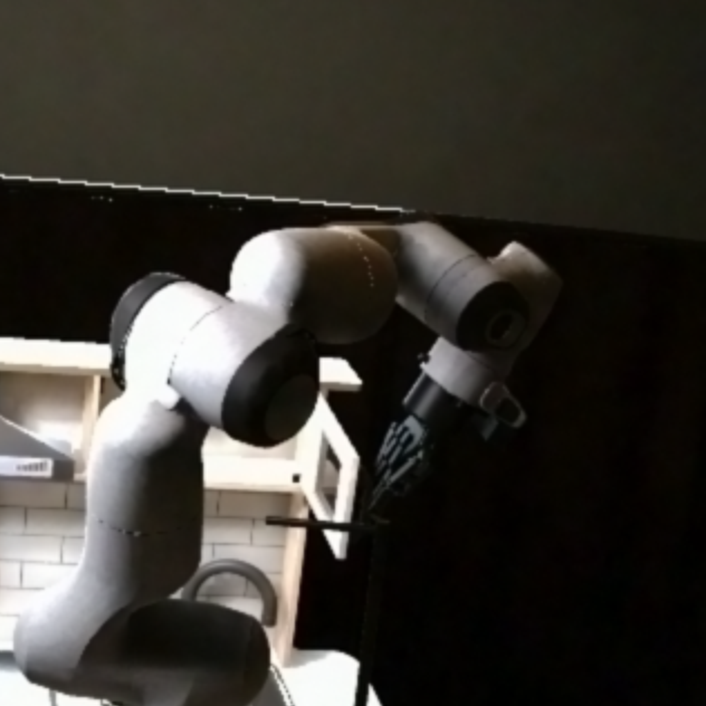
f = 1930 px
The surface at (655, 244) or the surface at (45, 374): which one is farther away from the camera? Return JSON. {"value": "surface at (655, 244)"}
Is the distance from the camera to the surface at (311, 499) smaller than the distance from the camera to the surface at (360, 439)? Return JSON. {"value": true}
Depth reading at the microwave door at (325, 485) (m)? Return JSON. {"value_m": 2.29}
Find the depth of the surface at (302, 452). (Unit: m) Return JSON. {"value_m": 2.44}
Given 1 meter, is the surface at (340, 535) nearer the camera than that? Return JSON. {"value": false}
